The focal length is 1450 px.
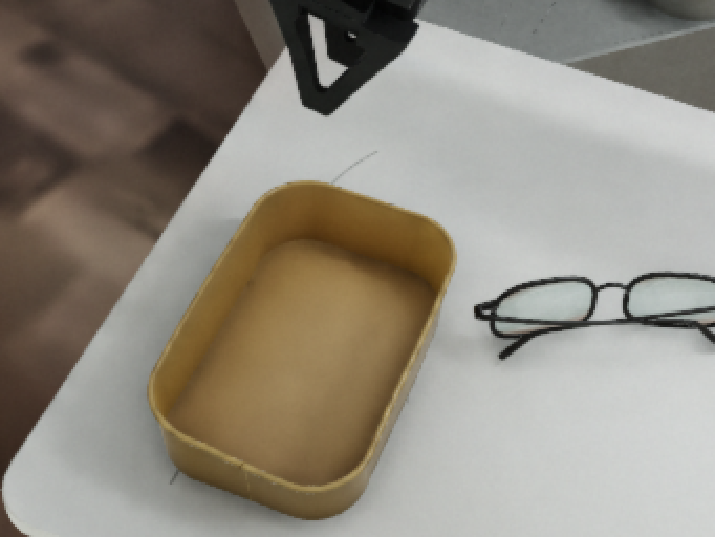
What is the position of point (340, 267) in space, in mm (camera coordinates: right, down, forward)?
(-9, -1, 780)

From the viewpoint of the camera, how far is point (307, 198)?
0.771 metres

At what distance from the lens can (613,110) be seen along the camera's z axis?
0.867 m

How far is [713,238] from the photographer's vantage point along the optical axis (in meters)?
0.809

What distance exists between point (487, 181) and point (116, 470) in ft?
0.875

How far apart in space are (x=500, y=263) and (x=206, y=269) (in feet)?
0.519

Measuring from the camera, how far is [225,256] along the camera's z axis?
2.398 ft

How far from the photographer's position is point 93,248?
1.348m

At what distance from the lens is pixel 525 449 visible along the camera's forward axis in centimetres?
72.2

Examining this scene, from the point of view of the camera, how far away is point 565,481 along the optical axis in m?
0.711

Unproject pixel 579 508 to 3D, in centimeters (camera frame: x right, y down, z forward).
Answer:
(10.8, 11.7, 70.2)

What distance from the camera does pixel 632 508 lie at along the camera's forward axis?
2.306ft

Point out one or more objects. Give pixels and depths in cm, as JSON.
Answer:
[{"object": "yellow-brown rectangular container", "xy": [340, 328], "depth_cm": 75.6}, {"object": "folded spectacles", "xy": [688, 307], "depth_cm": 75.9}]

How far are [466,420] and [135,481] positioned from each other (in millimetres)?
163
